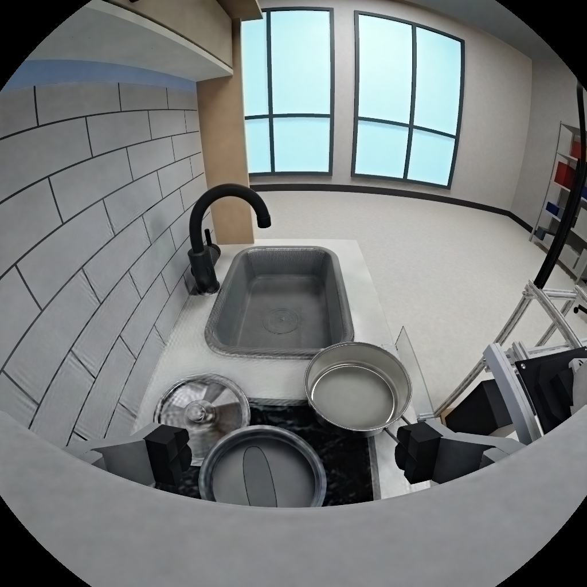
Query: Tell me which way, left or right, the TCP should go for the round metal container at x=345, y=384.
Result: That's right.
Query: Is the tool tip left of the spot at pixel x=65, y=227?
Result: nope
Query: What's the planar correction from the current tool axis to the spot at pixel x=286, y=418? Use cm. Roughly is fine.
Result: It's 1 centimeter left and 4 centimeters down in the gripper's frame.
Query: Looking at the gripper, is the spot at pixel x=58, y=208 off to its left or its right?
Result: Looks like left.
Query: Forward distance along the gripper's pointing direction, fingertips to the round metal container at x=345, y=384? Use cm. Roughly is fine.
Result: 15 centimeters forward.
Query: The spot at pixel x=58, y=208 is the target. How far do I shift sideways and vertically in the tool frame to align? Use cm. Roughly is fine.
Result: You'd move 16 centimeters left and 12 centimeters up.
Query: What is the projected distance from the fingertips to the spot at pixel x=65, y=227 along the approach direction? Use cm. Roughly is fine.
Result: Around 3 centimeters forward.
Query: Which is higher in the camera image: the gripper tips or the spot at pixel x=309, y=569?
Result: In the camera image, the gripper tips appear higher than the spot at pixel x=309, y=569.
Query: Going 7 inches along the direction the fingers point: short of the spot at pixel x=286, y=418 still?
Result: nope
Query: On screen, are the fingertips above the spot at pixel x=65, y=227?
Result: Nope.
